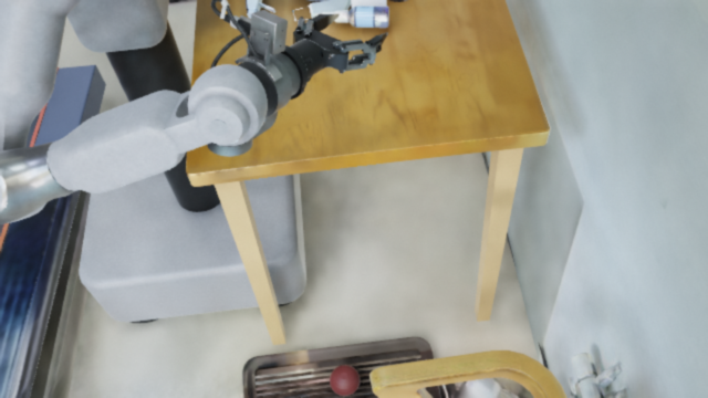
> From this vantage point, how far off is the small dark red sphere seen at (339, 377)?
[1] 1.54 m
[2] 4.20 m
[3] 2.55 m
[4] 6.92 m
[1] 1.54 m
> Distance from camera to the spot at pixel (66, 37): does it exceed 1.1 m?
[1] Yes
[2] No
[1] Yes
> In this picture, how far from the camera is the wooden chair seen at (528, 372)?
[1] 8.50 m
[2] 1.90 m
[3] 0.90 m
[4] 4.02 m
[3] 0.90 m
> If you measured straight from the spot at pixel (314, 281) to the spot at pixel (217, 45) with a ruler, what would you get?
[1] 0.76 m
[2] 0.50 m
[1] 0.76 m
> From the viewpoint of this shot, is the spot at pixel (314, 281) under 0.9 m away?
[1] No
[2] Yes
[1] No
> How far away does the spot at pixel (124, 339) sit from the point where this was shot?
[1] 1.10 m
[2] 1.72 m
[2] 1.72 m
